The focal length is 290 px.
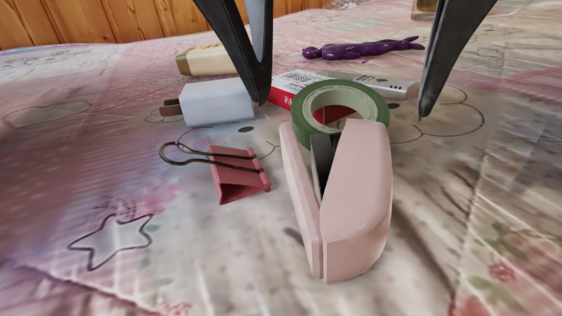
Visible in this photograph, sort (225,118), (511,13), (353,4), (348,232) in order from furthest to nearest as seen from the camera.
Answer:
(353,4) > (511,13) > (225,118) > (348,232)

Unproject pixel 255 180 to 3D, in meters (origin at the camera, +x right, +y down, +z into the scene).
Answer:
(-0.010, 0.009, 0.118)

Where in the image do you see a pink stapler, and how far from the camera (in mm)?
(361, 167), 86 mm

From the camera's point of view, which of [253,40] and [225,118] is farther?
[225,118]

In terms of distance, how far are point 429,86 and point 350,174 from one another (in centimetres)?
5.8

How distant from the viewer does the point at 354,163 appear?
0.088 m

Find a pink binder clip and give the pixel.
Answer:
(243, 168)

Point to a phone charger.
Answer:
[199,108]

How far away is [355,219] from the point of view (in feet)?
0.234

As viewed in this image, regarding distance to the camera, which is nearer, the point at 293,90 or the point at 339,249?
the point at 339,249

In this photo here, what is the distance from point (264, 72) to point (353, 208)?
0.328 ft

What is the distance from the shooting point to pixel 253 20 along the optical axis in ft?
0.494

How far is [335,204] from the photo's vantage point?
7.6cm

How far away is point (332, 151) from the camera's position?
3.95 inches

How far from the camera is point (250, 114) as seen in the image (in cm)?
18.1

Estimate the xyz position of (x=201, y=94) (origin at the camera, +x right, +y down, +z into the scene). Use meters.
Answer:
(-0.047, -0.038, 0.173)

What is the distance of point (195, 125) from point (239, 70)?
0.057 meters

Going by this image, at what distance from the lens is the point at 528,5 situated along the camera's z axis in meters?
0.437

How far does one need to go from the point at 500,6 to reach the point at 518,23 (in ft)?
0.487

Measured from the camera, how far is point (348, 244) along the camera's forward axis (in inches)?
2.76
